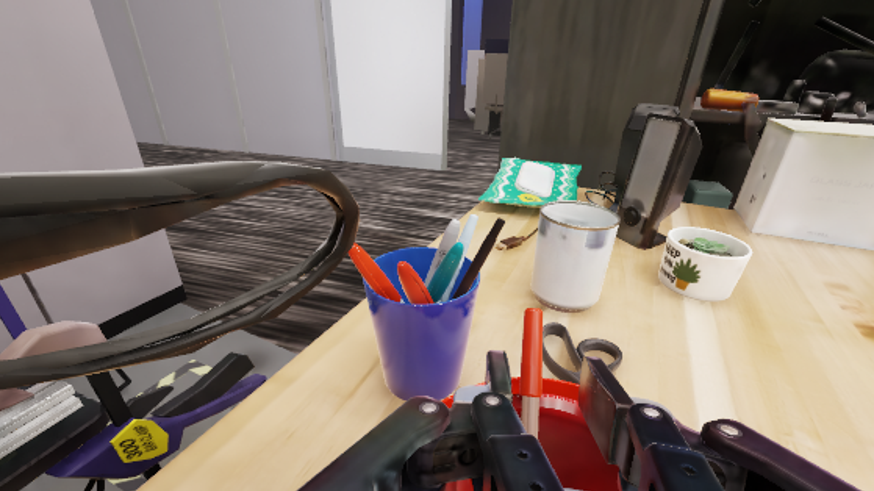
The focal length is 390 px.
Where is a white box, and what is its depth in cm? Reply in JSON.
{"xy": [871, 194], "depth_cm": 52.7}
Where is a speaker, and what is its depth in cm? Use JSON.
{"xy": [660, 154], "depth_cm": 49.6}
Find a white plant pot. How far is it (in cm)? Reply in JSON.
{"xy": [685, 266], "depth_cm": 41.8}
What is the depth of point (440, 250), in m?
0.273
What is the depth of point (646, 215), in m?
0.522
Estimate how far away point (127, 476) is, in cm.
36.8
